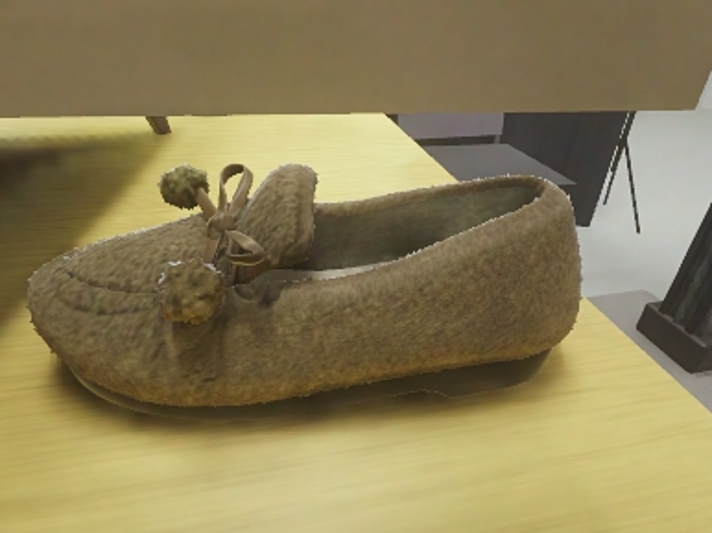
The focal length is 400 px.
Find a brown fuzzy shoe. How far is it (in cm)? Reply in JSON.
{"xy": [401, 307], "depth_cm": 14.7}
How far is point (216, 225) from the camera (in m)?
0.160
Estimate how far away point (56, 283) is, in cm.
16.5
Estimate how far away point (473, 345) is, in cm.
15.5
